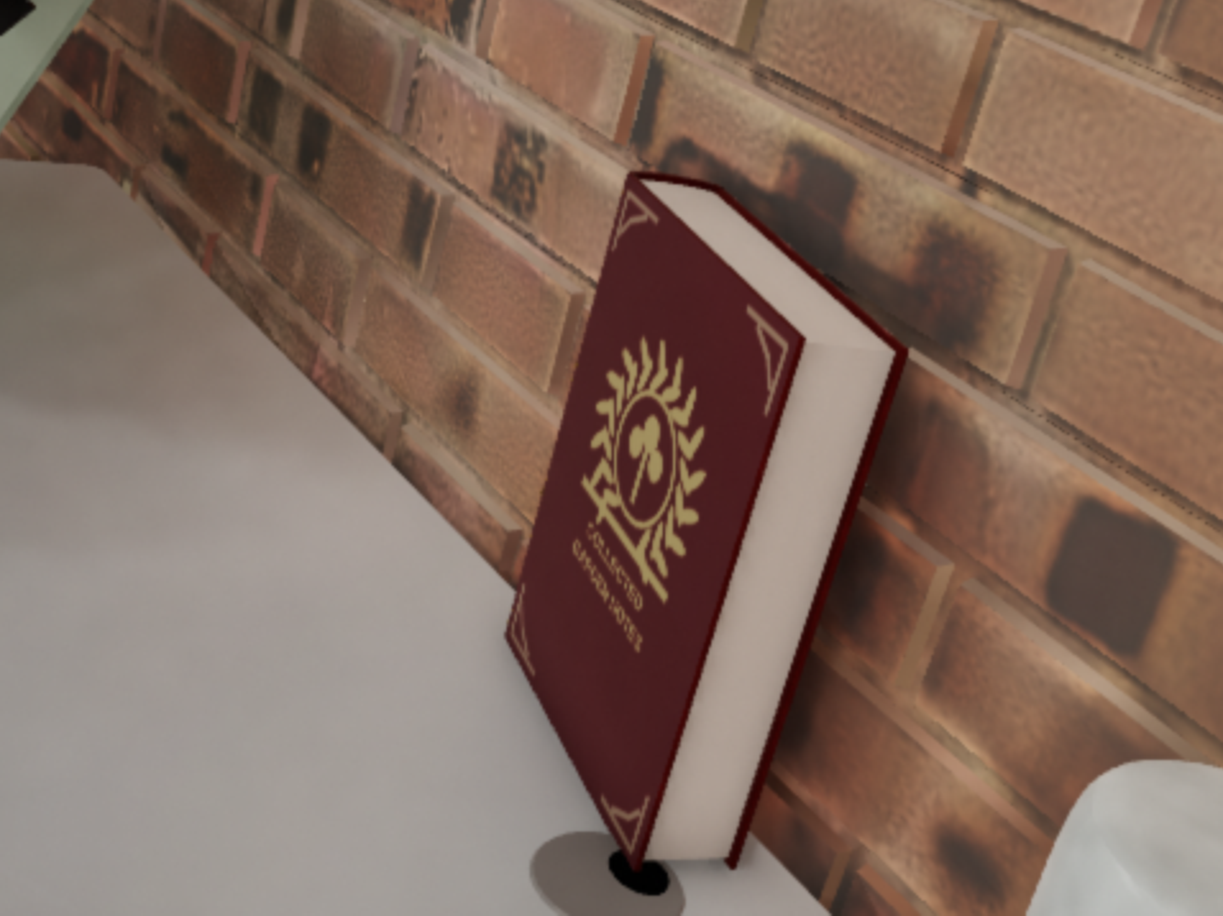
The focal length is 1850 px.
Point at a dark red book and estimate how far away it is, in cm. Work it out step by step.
Location: (725, 354)
Edge pixels: (613, 836), (775, 235)
Size in pixels = √((775 - 613)² + (836 - 235)²) = 622 px
Real size ≈ 22.7 cm
Distance = focal length · real size / size in pixels = 1850 · 22.7 / 622 = 67.5 cm
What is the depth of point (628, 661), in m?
0.676
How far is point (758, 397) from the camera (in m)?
0.604
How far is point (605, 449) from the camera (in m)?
0.711
